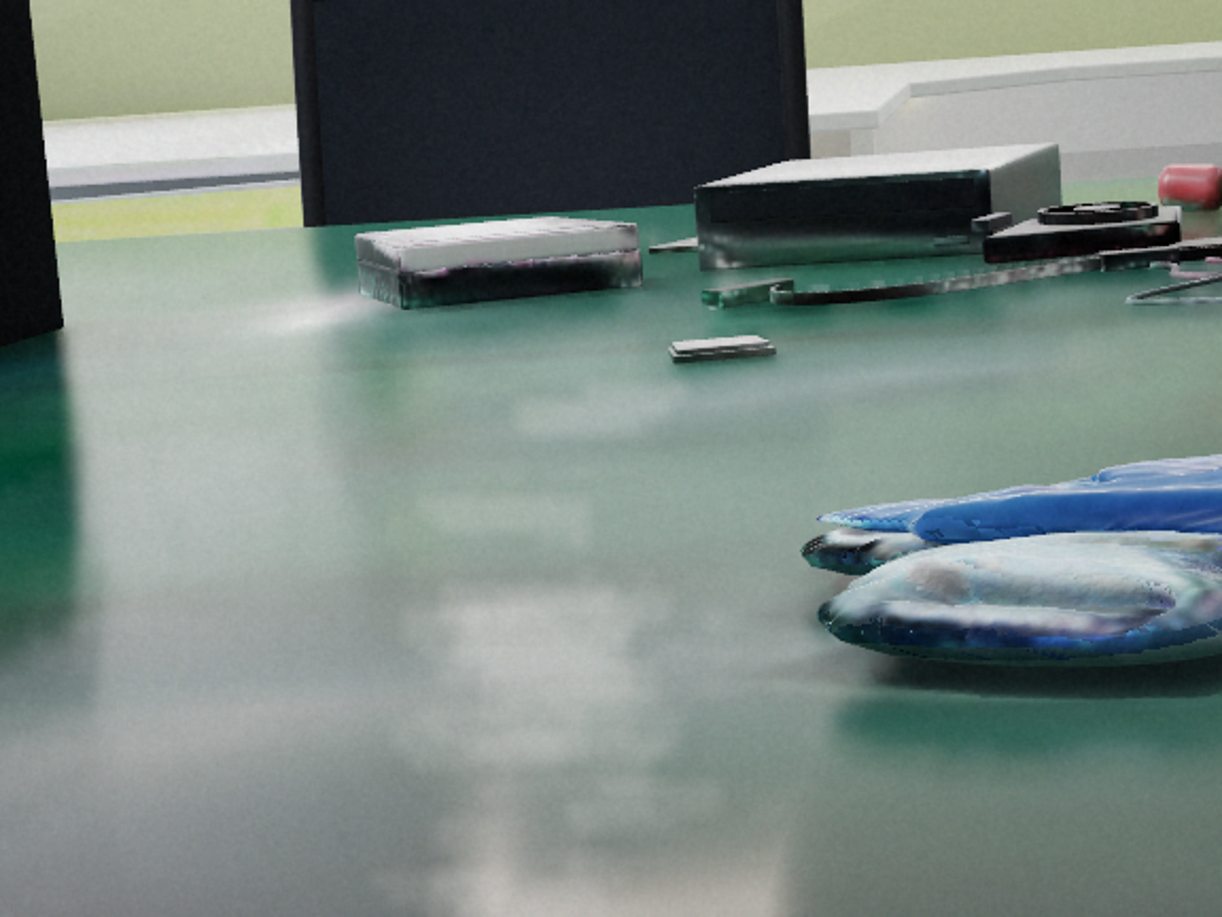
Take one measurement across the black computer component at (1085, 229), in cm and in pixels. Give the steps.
True size ~ 9.9 cm
Opposite edges: (984, 238), (1181, 221)
Apparent size = sqrt((1181 - 984)**2 + (238 - 221)**2) = 198 px
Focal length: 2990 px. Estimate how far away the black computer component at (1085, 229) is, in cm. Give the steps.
Depth = focal length * true size / apparent size = 2990 * 9.9 / 198 = 149.5 cm
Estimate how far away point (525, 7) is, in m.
2.45
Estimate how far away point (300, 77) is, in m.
2.45
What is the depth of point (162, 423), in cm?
109.3
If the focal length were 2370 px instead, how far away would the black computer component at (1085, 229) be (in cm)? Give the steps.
Depth = focal length * true size / apparent size = 2370 * 9.9 / 198 = 118.5 cm
